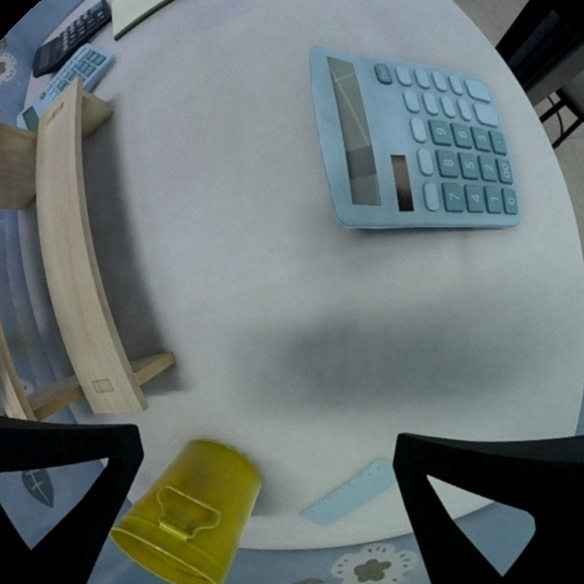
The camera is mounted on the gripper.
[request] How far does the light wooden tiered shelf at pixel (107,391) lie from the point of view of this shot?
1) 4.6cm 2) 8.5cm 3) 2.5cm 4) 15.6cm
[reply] 4
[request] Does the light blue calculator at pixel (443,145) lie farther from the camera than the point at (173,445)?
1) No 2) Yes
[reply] 1
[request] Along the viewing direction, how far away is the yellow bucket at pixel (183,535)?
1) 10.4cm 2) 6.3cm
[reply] 1
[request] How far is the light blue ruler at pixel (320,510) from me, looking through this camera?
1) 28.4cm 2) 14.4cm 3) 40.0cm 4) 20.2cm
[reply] 4
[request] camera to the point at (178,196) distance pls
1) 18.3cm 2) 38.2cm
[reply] 1
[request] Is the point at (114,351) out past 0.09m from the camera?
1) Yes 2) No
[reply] 1
